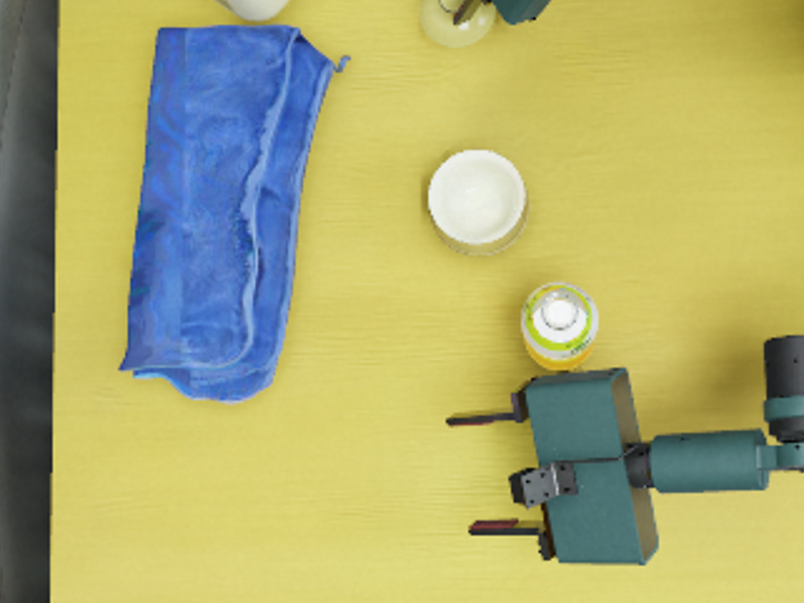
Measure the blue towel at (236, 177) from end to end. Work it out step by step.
True size ≈ 37.1 cm
Endpoints: (210, 400), (255, 25)
Size in the image = √((255 − 210)² + (400 − 25)²) = 378 px
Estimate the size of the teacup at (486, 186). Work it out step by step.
True size ≈ 8.9 cm
Endpoints: (443, 230), (510, 162)
Size in the image = √((510 − 443)² + (230 − 162)²) = 95 px
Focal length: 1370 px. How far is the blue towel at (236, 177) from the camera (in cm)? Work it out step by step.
Depth = focal length × true size ÷ size in the image = 1370 × 37.1 ÷ 378 = 134.5 cm
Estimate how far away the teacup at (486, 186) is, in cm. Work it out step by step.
Depth = focal length × true size ÷ size in the image = 1370 × 8.9 ÷ 95 = 128.3 cm
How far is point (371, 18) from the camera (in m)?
1.38
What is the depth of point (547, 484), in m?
1.09
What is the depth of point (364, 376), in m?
1.32
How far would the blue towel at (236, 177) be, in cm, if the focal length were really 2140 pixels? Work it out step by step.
Depth = focal length × true size ÷ size in the image = 2140 × 37.1 ÷ 378 = 210.0 cm
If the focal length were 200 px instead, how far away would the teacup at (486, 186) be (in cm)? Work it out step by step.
Depth = focal length × true size ÷ size in the image = 200 × 8.9 ÷ 95 = 18.7 cm
